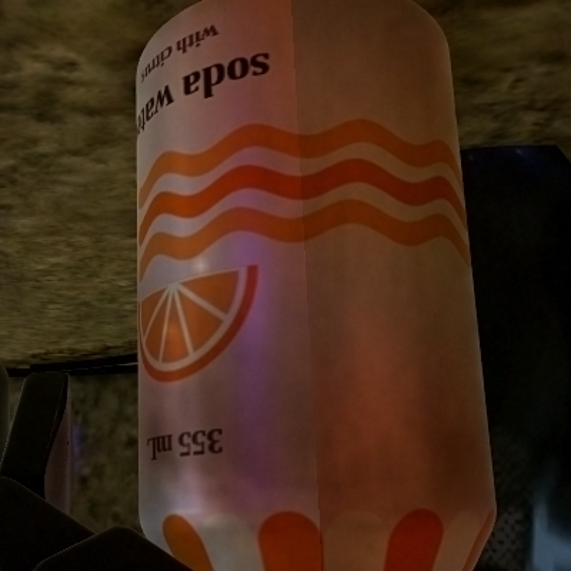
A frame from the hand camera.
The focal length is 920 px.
Compute the x-y correction (gripper frame, no approach) needed to point the gripper at the spot at pixel 159,82. A rough figure will do.
That's 3 centimeters to the left and 5 centimeters up.
Left or right: where is the spot at pixel 182,164 relative to the jaws?
Left, that's it.
From where the fingers are now, what move reaches the spot at pixel 279,2? Give all three directions. A rough figure will do.
The fingertips need to go 1 centimeter to the left, 7 centimeters up and 2 centimeters forward.
